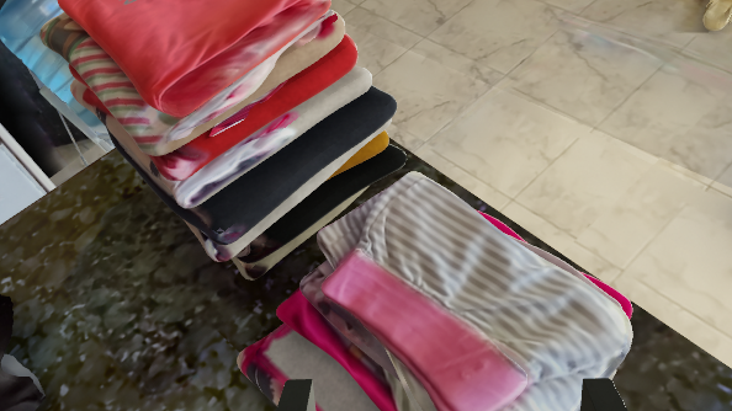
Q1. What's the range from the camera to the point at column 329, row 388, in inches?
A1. 19.1 inches

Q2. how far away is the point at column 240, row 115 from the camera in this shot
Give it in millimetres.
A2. 474 millimetres

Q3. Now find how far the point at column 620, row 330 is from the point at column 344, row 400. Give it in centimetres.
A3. 19.5 centimetres

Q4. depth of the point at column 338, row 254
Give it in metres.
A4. 0.497 metres

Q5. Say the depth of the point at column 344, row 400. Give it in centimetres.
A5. 47.5 centimetres

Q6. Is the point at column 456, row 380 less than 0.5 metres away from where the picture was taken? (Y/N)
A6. Y

